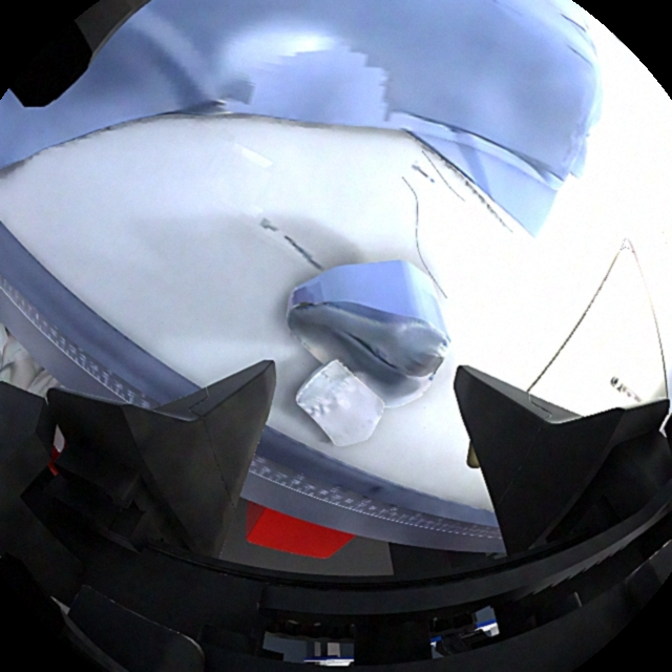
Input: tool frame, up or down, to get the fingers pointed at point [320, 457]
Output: down
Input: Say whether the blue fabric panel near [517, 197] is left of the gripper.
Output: no
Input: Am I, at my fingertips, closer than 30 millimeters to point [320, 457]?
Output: no
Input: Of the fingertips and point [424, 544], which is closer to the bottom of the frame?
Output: point [424, 544]
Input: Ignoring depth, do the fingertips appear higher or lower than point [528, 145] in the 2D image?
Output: lower
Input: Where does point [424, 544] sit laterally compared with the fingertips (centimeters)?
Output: right: 6.8 centimeters
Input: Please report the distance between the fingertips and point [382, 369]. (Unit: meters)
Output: about 0.009 meters
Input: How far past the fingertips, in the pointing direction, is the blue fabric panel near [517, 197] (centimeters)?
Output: about 1.8 centimeters
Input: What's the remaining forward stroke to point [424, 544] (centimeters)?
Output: about 2.5 centimeters
